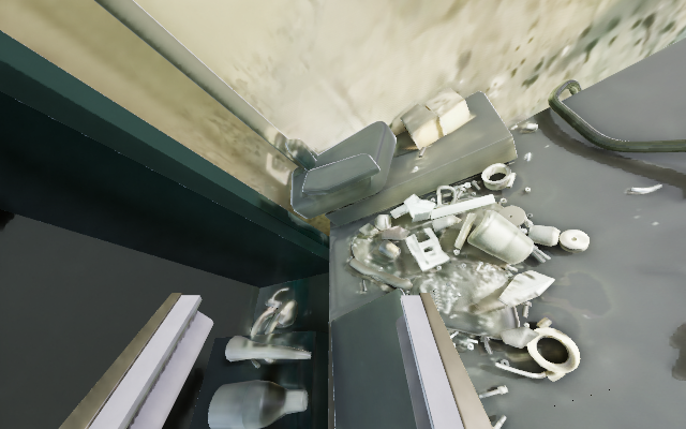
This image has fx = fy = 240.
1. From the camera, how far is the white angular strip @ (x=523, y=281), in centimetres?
18.7 cm
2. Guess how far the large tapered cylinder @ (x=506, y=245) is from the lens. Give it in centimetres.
19.0 cm
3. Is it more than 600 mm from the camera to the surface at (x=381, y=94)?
no
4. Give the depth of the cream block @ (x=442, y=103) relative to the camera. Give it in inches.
11.0 in
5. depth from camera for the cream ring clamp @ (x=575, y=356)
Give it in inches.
6.2 in
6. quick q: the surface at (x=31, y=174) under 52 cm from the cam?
yes
